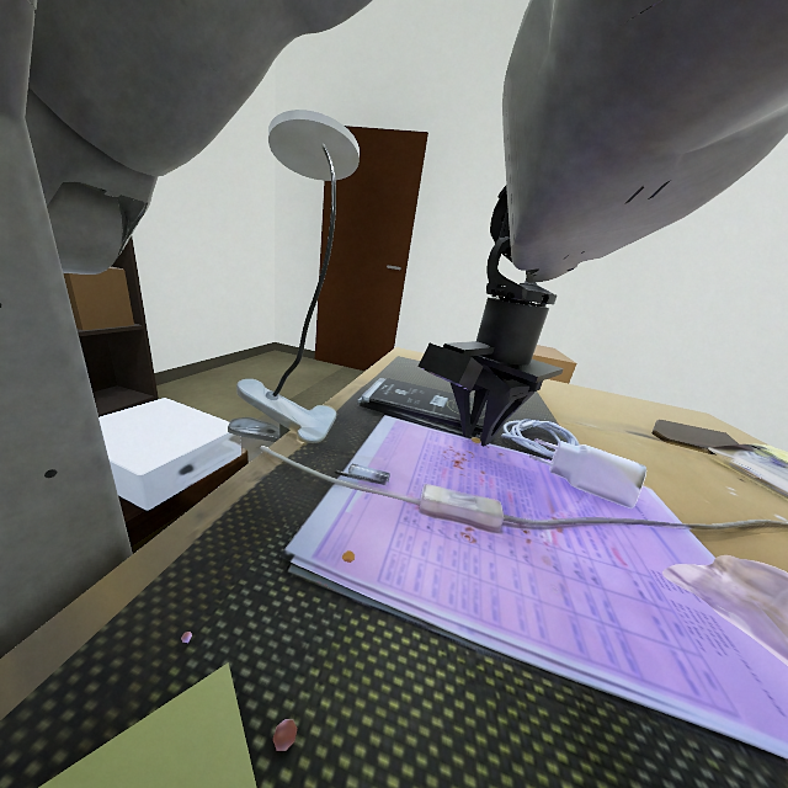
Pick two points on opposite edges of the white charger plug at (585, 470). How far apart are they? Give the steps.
Real span ~ 4.2 cm
Edges: (579, 489), (593, 448)
Span in the image = sqrt((593 - 579)**2 + (489 - 448)**2) = 43 px
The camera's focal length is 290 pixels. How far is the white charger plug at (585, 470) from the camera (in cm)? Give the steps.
Depth = focal length * real span / span in the image = 290 * 4.2 / 43 = 28.3 cm
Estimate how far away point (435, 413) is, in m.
0.361
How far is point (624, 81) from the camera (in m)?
0.080
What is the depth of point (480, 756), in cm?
11.2
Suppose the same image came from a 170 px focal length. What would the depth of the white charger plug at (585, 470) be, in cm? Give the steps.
Depth = focal length * real span / span in the image = 170 * 4.2 / 43 = 16.6 cm
